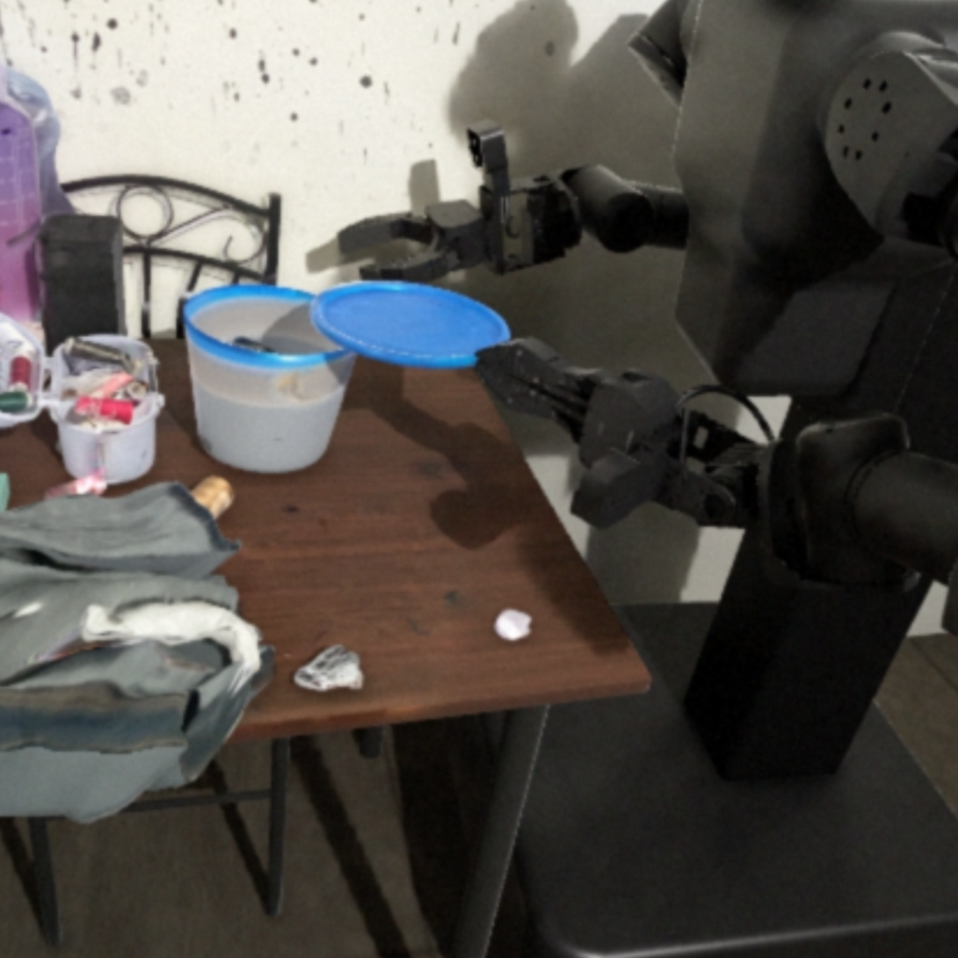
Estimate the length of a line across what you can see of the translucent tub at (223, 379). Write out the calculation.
Physical span ~ 14.8 cm
Edges: (192, 379), (347, 379)
Span in pixels = 347 - 192 = 155 px
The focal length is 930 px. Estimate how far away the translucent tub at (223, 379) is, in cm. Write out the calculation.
Depth = focal length * physical span / span in pixels = 930 * 14.8 / 155 = 88.8 cm
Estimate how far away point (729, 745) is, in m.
1.211
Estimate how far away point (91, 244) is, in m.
0.976
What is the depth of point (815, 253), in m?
0.777
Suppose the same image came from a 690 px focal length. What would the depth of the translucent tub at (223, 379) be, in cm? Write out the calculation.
Depth = focal length * physical span / span in pixels = 690 * 14.8 / 155 = 65.9 cm
